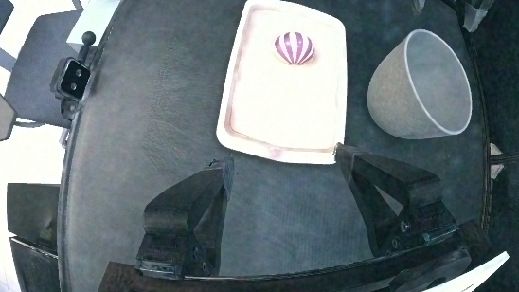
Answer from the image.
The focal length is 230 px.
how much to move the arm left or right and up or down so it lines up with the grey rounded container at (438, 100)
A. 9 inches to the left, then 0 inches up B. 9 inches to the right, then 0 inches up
B
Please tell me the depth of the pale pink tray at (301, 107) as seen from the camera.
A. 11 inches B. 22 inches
A
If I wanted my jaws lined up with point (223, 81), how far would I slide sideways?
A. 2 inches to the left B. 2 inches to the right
A
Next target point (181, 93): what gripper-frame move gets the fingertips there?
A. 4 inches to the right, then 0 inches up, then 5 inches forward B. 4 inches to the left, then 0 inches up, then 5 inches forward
B
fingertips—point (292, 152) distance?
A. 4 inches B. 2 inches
A
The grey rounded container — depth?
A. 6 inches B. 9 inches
B
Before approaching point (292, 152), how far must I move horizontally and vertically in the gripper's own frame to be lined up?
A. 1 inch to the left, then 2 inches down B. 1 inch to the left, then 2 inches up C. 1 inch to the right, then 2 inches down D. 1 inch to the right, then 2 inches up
C
